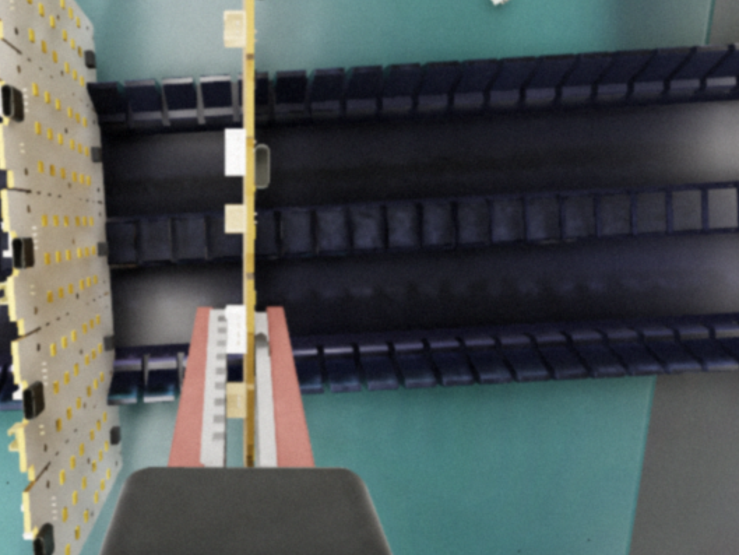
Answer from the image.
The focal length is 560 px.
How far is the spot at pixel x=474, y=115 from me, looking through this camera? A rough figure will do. 28 cm from the camera.
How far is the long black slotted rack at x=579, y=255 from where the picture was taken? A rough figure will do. That's 30 cm.
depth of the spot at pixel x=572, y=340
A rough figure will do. Around 28 cm.
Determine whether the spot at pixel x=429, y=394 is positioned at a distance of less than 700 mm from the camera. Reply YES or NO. YES.
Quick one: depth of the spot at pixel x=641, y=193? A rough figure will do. That's 29 cm.
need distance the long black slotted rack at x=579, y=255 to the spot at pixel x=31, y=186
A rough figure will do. Straight line: 25 cm.
